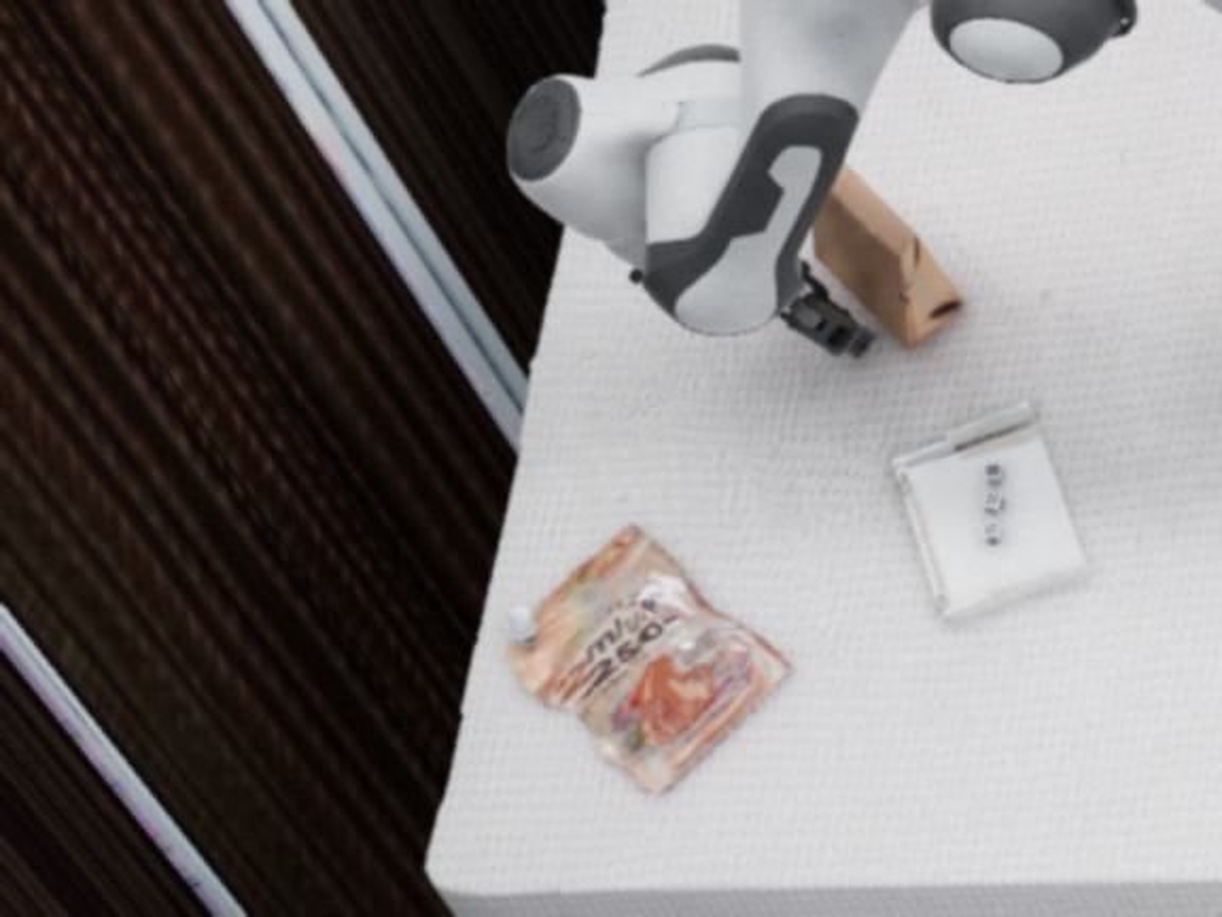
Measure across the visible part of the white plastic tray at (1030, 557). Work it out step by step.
Physical span ≈ 10.0 cm
Edges: (916, 539), (1060, 489)
Span in the image = √((1060 − 916)² + (539 − 489)²) = 152 px
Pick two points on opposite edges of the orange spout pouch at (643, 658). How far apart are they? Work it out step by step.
Physical span ≈ 11.6 cm
Edges: (583, 725), (700, 596)
Span in the image = √((700 − 583)² + (725 − 596)²) = 174 px
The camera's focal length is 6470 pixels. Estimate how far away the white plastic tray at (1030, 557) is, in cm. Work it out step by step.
Distance from the camera = focal length × physical span ÷ span in the image = 6470 × 10.0 ÷ 152 = 425.7 cm
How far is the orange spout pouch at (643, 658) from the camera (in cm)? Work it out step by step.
Distance from the camera = focal length × physical span ÷ span in the image = 6470 × 11.6 ÷ 174 = 431.3 cm
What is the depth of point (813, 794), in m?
4.16
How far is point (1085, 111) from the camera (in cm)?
440.6
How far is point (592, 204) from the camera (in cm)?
411.2
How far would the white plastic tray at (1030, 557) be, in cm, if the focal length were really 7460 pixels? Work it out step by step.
Distance from the camera = focal length × physical span ÷ span in the image = 7460 × 10.0 ÷ 152 = 490.8 cm
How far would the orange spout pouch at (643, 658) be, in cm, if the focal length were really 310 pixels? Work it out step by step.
Distance from the camera = focal length × physical span ÷ span in the image = 310 × 11.6 ÷ 174 = 20.7 cm
